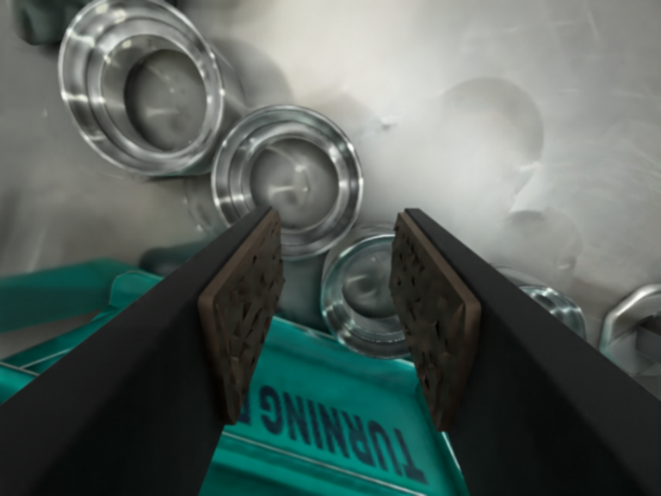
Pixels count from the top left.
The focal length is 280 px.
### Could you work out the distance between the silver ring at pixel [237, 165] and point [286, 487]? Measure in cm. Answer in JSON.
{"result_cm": 13.6}

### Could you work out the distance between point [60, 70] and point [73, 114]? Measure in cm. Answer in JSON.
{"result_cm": 1.8}

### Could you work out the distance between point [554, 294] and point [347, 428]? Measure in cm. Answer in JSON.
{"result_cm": 13.0}

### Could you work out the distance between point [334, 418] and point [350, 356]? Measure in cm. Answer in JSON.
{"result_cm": 4.6}

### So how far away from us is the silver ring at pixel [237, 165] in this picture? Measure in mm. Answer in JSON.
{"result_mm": 142}

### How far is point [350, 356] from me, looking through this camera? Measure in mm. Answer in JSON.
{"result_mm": 180}

